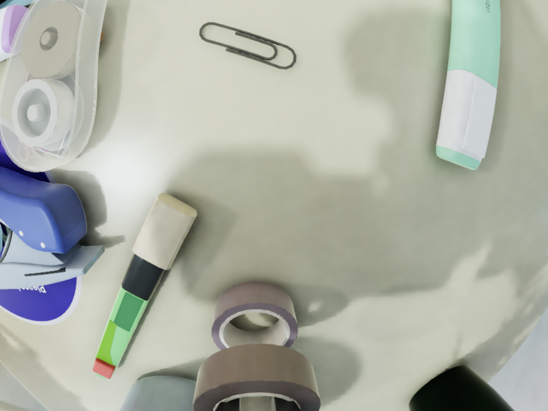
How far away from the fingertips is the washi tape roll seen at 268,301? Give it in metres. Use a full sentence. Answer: The washi tape roll seen at 268,301 is located 0.04m from the end effector's fingertips.
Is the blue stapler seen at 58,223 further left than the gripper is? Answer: yes
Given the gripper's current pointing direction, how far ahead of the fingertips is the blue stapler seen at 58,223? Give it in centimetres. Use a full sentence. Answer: Depth-wise, along the approach, the blue stapler seen at 58,223 lies in front of the fingers by 2cm.
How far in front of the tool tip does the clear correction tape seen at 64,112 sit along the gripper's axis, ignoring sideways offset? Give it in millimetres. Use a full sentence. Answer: The forward distance from the fingertips along the approach axis to the clear correction tape seen at 64,112 is 17mm.
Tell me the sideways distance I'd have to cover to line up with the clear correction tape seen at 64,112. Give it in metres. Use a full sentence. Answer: Relative to the jaws, the side-to-side position of the clear correction tape seen at 64,112 is 0.06m left.
